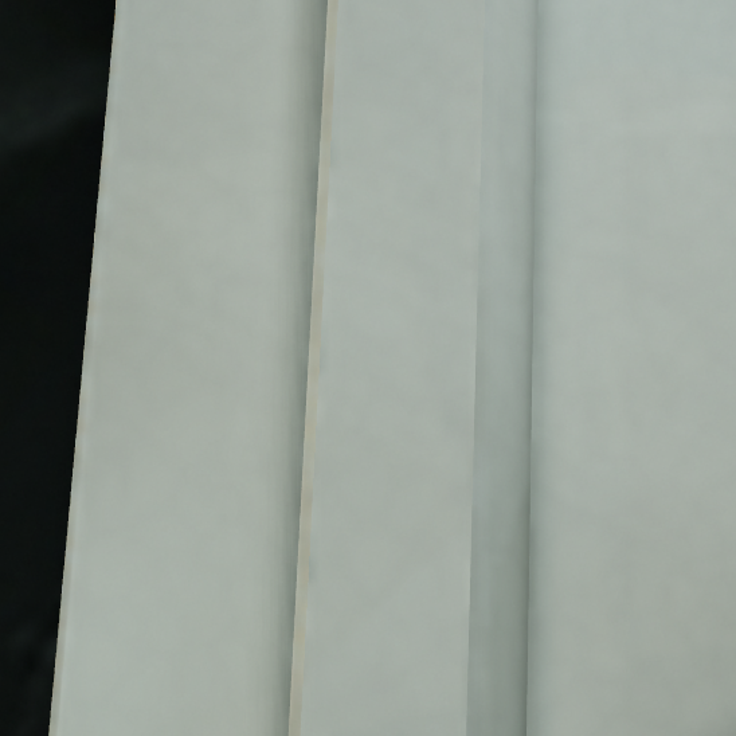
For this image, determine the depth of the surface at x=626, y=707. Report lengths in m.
0.079 m

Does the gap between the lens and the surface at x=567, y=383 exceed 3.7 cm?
yes

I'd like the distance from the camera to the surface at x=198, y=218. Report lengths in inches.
3.6 in

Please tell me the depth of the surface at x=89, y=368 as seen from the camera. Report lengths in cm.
8.8 cm

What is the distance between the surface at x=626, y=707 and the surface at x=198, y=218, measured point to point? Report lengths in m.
0.054 m

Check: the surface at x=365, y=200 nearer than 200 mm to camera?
yes

